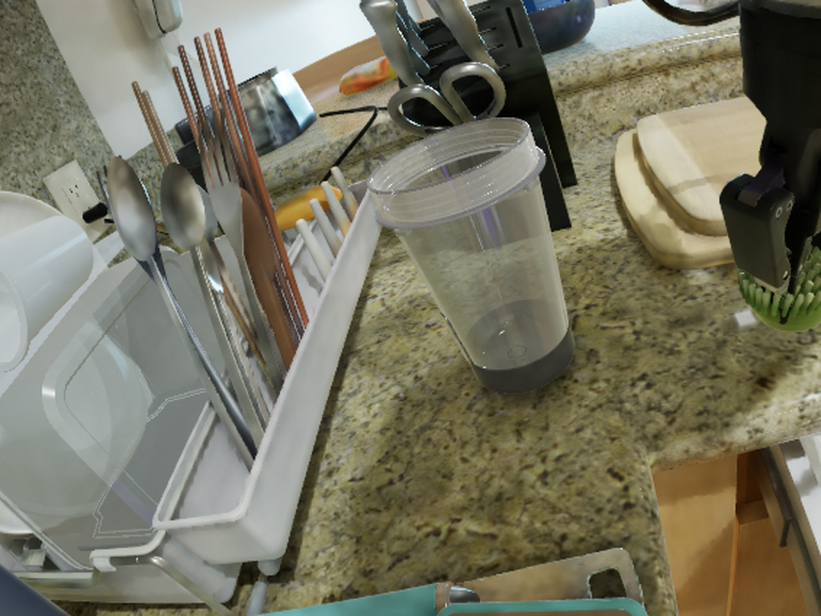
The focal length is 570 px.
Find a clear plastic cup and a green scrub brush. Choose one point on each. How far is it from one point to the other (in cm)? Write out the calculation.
Clear plastic cup: at (495, 205), depth ≈ 28.3 cm
Green scrub brush: at (818, 300), depth ≈ 26.2 cm
Offset across the image ≈ 18.2 cm
Depth offset = 28.3 − 26.2 = 2.1 cm
Total distance = √(offset across the image² + depth offset²) = √(18.2² + 2.1²) = 18.3 cm
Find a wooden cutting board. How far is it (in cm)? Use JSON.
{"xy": [653, 225], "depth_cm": 44.7}
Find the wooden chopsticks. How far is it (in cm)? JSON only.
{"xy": [244, 123], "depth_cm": 33.0}
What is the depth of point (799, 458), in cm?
33.1
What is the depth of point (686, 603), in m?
0.49
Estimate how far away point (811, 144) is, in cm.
20.4
